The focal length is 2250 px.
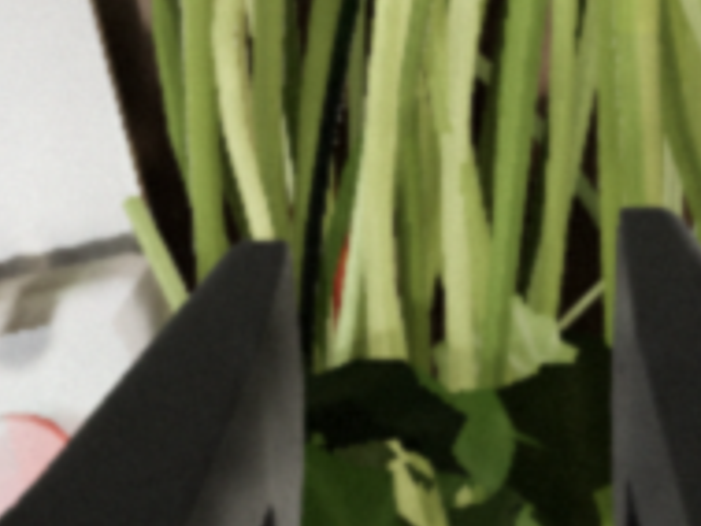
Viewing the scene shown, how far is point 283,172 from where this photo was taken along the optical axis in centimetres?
17.9

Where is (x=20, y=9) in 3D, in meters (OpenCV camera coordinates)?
(-0.027, -0.021, 0.186)

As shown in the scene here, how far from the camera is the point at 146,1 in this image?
191mm

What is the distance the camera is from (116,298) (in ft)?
0.595

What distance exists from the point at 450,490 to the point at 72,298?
3.4 cm

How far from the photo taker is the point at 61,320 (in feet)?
0.596

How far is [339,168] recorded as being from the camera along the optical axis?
192mm

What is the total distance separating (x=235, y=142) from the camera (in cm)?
17.8

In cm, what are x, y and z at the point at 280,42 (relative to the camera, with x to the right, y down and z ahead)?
(-0.6, -1.7, 17.7)

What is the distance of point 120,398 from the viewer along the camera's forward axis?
0.337ft

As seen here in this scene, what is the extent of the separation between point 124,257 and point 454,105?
0.031 meters

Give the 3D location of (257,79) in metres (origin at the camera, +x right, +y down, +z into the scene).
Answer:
(-0.007, -0.014, 0.177)

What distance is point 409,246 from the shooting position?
0.179 m

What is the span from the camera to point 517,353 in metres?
0.181
